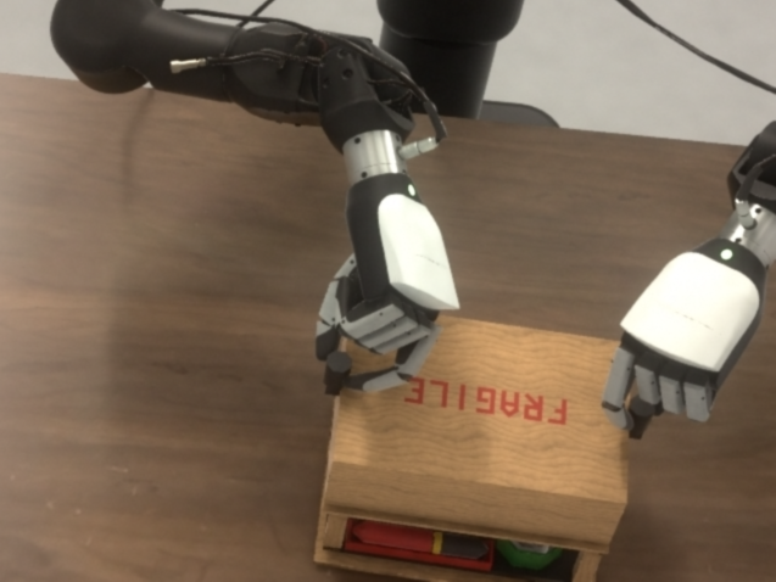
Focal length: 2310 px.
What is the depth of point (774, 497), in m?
2.000
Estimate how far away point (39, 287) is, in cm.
205.2
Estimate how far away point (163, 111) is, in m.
2.183
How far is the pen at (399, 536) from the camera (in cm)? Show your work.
True size ≈ 6.7 cm
Opposite edges: (353, 529), (433, 541)
Size in pixels = √((433 − 353)² + (541 − 529)²) = 81 px
Distance from the camera = focal length × true size ÷ size in pixels = 2310 × 6.7 ÷ 81 = 191.1 cm
